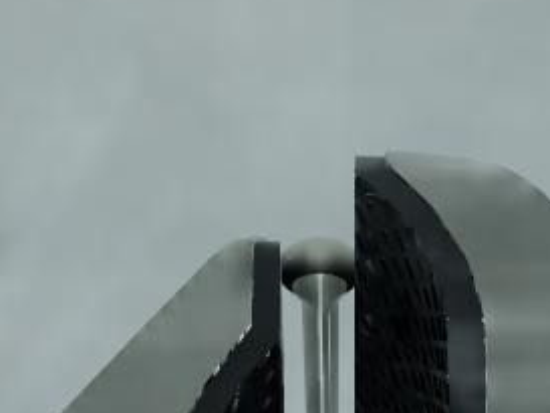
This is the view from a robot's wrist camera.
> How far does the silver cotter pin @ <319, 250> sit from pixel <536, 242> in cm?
3.9 cm
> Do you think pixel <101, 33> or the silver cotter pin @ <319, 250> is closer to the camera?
the silver cotter pin @ <319, 250>
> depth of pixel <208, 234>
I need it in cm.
24.4 cm
